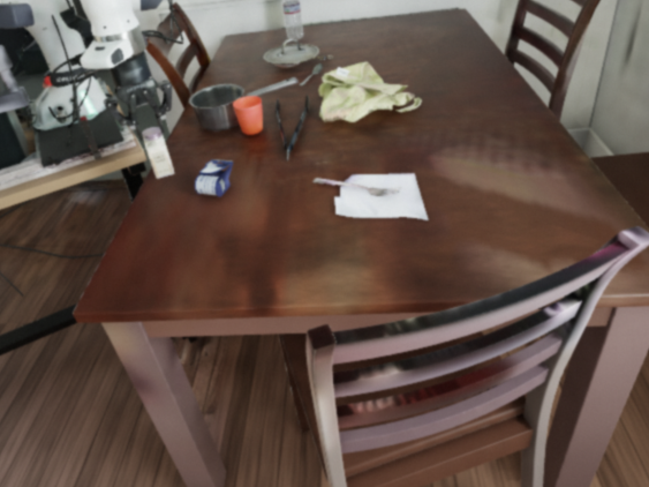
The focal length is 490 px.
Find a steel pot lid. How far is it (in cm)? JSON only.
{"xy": [286, 51], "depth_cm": 169.7}
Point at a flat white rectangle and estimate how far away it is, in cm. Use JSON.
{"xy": [390, 203], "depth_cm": 98.3}
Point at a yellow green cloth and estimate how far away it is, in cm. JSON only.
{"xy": [347, 99], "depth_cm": 131.4}
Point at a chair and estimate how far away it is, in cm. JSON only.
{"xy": [434, 367], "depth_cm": 63.0}
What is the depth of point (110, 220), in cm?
241.2
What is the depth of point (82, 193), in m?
2.668
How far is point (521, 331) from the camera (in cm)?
64.3
